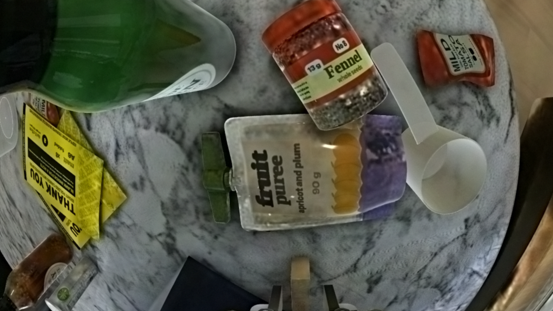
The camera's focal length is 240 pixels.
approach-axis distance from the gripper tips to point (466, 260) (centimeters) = 3
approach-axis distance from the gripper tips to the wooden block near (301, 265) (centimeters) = 1
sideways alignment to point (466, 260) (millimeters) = right: 175
